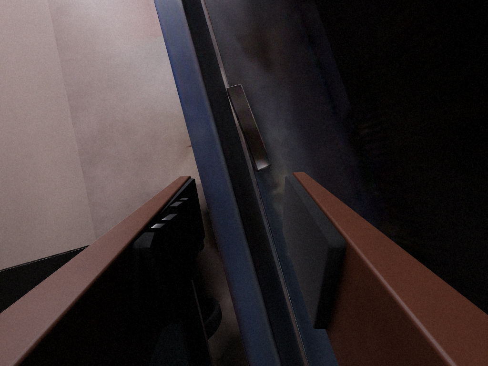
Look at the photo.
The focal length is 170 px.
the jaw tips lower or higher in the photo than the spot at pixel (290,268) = higher
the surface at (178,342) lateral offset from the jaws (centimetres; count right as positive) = -12.5
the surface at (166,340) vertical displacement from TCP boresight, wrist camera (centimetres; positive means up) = -36.5
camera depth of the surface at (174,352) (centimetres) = 31.6
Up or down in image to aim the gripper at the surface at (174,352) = down
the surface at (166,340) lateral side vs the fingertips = left
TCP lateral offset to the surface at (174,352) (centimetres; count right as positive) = -13.4
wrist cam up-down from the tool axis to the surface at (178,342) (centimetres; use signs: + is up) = -36.8
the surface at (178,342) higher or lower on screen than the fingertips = lower
